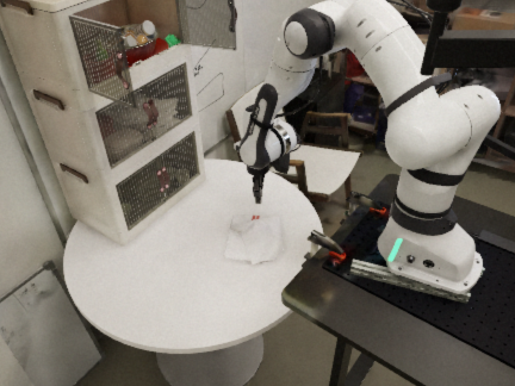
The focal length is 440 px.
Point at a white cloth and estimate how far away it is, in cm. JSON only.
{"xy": [265, 232], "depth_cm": 153.9}
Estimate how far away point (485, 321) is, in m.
0.928
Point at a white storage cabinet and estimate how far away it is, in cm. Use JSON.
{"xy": [62, 57], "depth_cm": 112.4}
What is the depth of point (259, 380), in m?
1.900
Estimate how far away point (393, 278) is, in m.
1.003
